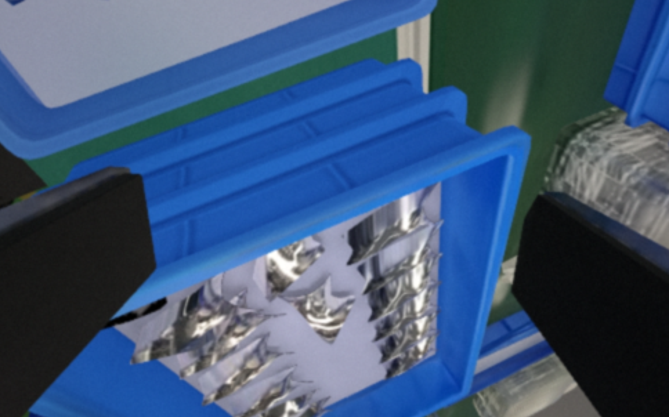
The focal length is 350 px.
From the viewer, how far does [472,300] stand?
41.5 cm

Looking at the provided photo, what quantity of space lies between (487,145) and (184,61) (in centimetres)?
27.5

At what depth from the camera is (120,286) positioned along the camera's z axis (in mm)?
68

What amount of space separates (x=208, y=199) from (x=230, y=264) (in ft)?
0.243

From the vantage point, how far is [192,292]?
13.24 inches

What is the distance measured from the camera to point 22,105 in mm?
296

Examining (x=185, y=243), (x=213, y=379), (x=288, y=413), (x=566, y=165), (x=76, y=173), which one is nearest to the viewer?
(x=185, y=243)

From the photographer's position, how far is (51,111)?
31.4 centimetres

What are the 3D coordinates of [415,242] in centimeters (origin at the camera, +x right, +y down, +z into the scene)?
(9.1, 3.7, 39.1)

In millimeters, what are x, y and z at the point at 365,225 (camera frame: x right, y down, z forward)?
(32, 17, 350)

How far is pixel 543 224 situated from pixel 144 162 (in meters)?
0.320

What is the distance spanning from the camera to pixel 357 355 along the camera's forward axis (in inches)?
21.61

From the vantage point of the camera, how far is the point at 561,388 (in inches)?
56.54

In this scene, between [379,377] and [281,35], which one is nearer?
[281,35]

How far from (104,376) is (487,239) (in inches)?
13.80

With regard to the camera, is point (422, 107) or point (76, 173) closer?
point (422, 107)

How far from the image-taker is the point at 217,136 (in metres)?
0.317

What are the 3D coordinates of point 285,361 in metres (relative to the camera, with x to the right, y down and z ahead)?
(-0.064, 0.204, 0.480)

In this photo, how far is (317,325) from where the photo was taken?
0.407 m

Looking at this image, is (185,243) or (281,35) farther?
(281,35)

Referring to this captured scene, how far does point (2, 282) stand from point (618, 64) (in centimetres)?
72.2

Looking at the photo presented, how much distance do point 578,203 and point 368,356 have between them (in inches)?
21.82

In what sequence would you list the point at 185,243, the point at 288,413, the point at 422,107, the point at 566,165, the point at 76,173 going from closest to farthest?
1. the point at 185,243
2. the point at 422,107
3. the point at 76,173
4. the point at 288,413
5. the point at 566,165
